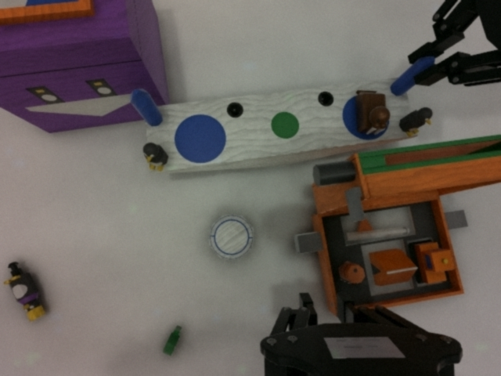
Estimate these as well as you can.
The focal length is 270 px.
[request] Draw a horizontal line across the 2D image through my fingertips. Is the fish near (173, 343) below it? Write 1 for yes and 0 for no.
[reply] 1
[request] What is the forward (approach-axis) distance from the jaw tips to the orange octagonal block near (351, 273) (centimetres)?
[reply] 3.6 cm
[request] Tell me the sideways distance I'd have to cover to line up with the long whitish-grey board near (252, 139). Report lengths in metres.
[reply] 0.051 m to the left
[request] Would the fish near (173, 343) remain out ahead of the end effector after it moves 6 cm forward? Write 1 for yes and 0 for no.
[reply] 0
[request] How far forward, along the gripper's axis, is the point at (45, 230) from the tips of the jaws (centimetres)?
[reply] 4.3 cm
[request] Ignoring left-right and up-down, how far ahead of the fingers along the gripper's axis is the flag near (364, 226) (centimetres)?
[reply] 6.0 cm
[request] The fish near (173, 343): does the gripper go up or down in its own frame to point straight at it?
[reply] down
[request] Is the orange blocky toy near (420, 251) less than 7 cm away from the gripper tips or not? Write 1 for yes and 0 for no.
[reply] 0
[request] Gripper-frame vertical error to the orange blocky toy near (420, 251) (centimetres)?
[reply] 2.6 cm up
